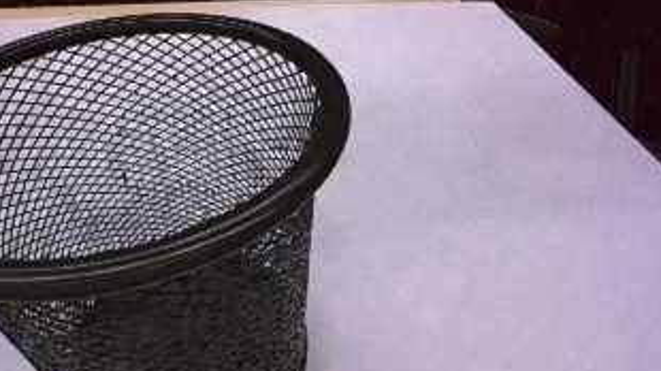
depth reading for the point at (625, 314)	7 inches
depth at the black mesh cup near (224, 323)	3 inches
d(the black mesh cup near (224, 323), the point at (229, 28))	3 inches
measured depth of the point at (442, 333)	6 inches
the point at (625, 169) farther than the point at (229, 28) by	5 inches
